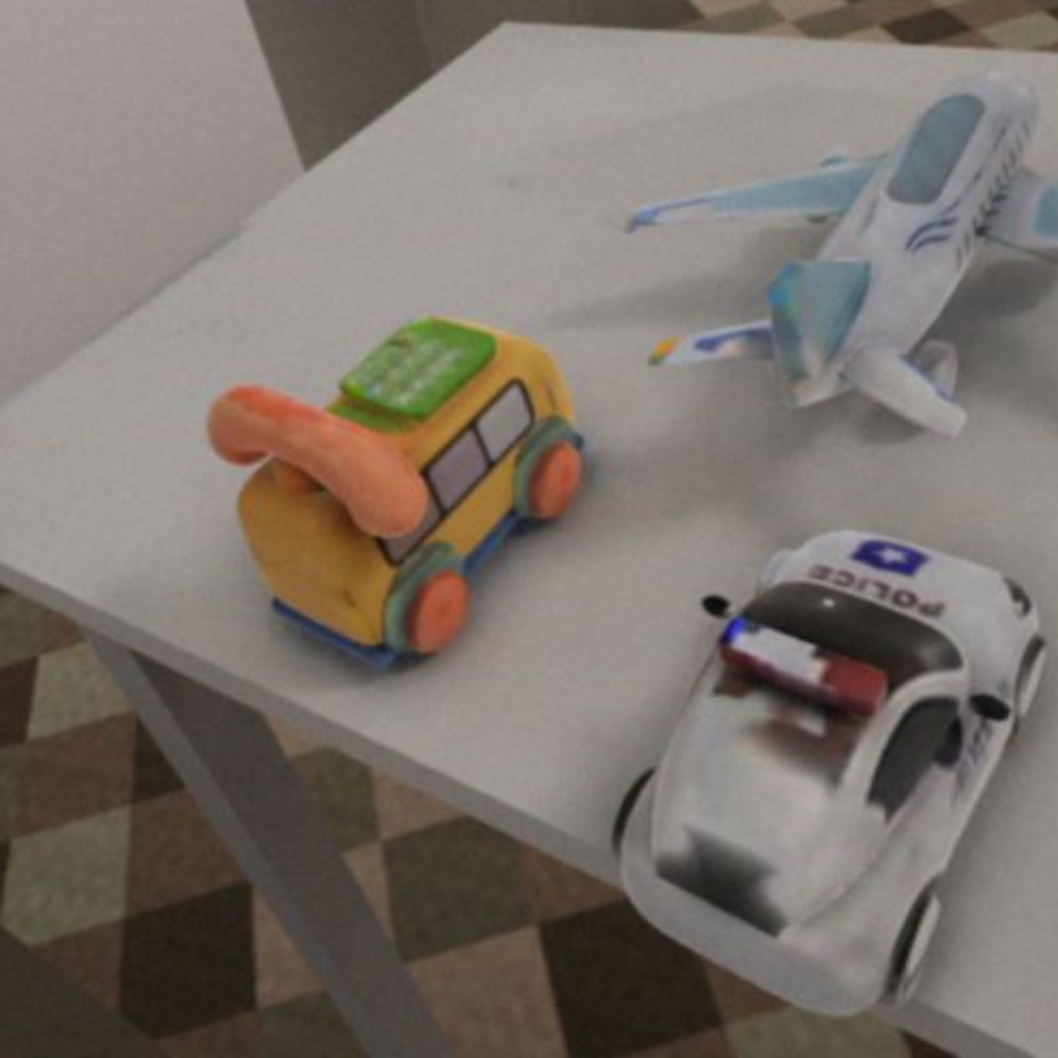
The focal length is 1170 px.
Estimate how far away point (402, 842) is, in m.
1.319
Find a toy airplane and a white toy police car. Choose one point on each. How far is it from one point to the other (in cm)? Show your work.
Toy airplane: pixel (838, 320), depth ≈ 37.4 cm
White toy police car: pixel (767, 780), depth ≈ 25.9 cm
Difference across the image ≈ 12.3 cm
Depth difference = 37.4 - 25.9 = 11.5 cm
Straight-line distance = √(difference across the image² + depth difference²) = √(12.3² + 11.5²) = 16.8 cm
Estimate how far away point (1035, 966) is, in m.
0.275
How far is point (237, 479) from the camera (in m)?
0.474
